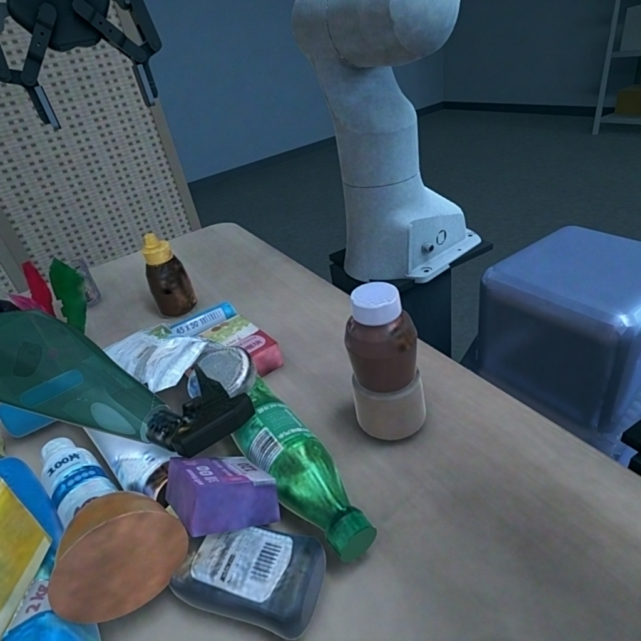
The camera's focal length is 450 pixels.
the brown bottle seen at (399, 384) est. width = 63 millimetres
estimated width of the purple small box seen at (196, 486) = 93 millimetres
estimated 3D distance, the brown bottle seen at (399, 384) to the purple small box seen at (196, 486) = 182 millimetres
